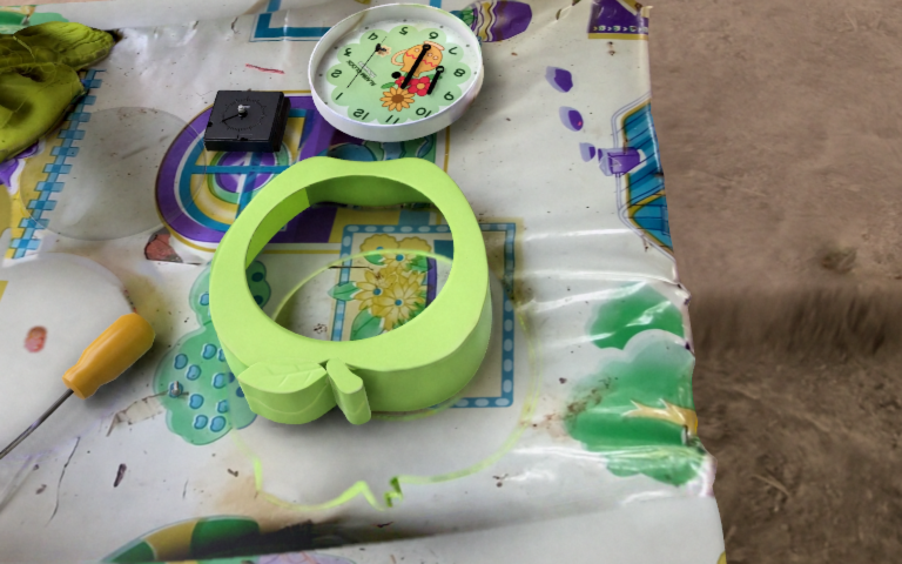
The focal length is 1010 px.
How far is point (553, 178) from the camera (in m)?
0.65
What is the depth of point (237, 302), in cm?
55.3
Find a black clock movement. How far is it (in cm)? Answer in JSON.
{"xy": [247, 126], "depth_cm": 67.7}
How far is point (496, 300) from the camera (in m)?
0.60
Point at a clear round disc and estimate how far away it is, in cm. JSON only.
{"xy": [121, 163], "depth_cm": 67.6}
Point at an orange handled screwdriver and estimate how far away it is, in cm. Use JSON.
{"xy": [80, 378], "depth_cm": 55.0}
